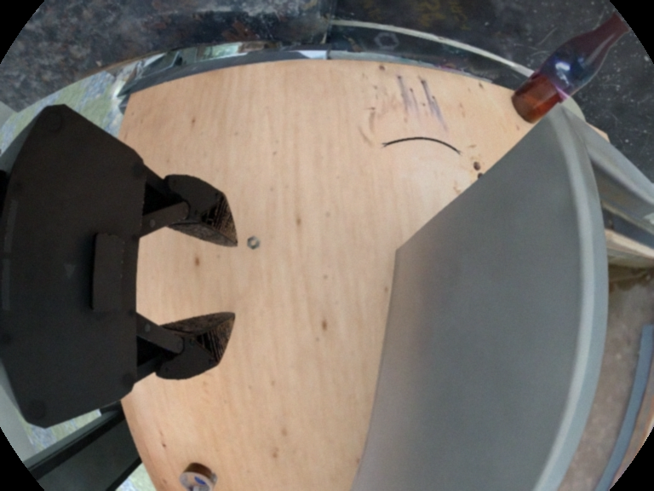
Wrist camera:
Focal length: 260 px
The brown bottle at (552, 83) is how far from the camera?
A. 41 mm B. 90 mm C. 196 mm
C.
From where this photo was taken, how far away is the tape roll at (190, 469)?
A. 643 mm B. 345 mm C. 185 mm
C.
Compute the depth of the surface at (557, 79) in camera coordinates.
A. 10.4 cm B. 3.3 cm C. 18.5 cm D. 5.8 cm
C.
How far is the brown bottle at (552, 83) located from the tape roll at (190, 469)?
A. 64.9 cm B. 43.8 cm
A.
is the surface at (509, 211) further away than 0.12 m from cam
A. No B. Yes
A.
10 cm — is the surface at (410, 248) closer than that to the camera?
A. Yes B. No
B.
